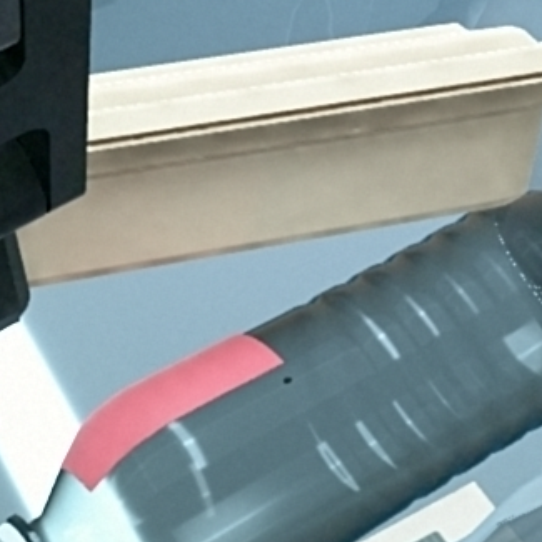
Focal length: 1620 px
> How far does the camera sit from the clear plastic bottle at [232, 517]? (Unit: inches)
The camera is 13.9 in from the clear plastic bottle at [232, 517].
> Estimate depth: the beige container at [299, 179]. (Unit: inches)
Estimated at 15.0 in.
> Which one is closer to the lens, the point at [30, 64] or the point at [154, 165], in this image?
The point at [30, 64] is nearer.
> distance the clear plastic bottle at [232, 517] and the beige container at [299, 179]
(Unit: inches)
About 3.1 in, straight-line.
> Please determine how far apart the point at [97, 260] and the point at [462, 45] are. (Unit: inches)
Somewhere around 3.9 in.
> Give the depth of the point at [502, 157] relative to the camera. (Unit: inches)
Estimated at 15.4 in.
